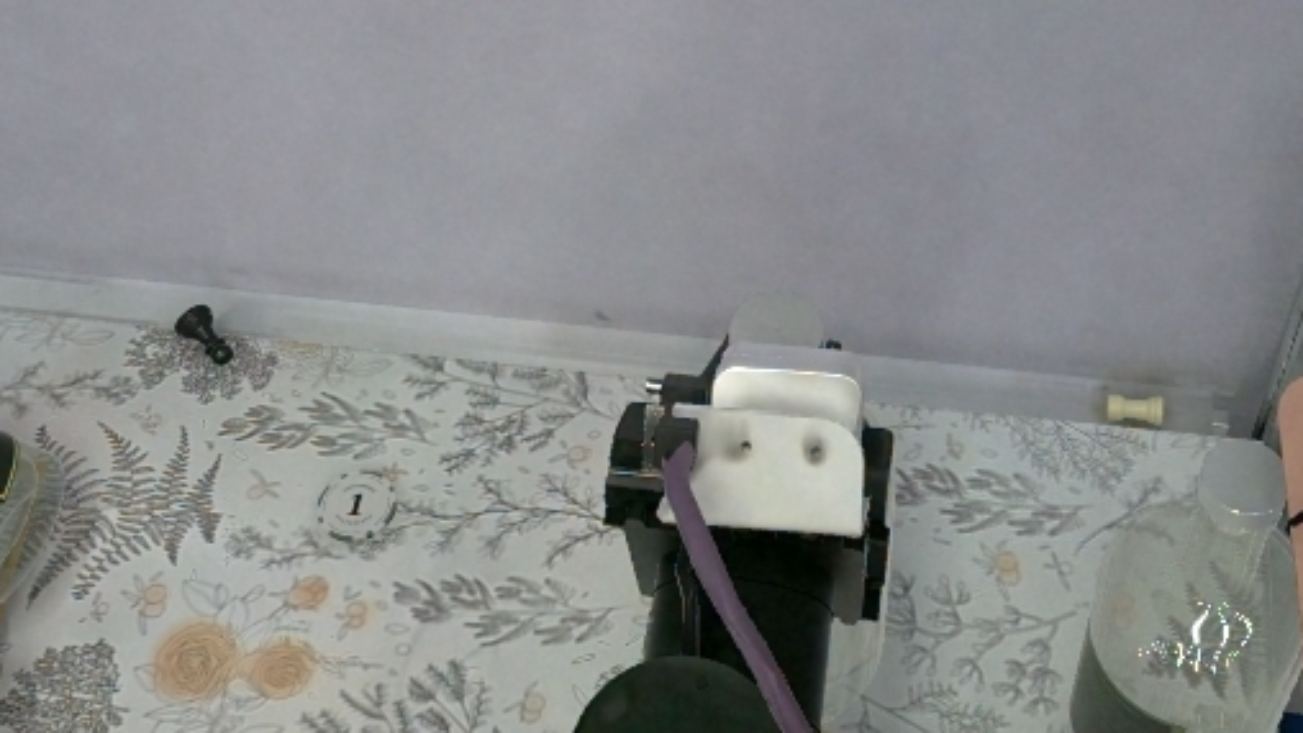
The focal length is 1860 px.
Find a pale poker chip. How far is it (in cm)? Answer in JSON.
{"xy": [365, 495], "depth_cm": 92.9}
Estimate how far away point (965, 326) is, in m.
0.978
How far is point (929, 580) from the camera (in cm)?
90.9
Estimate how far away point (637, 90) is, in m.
0.866
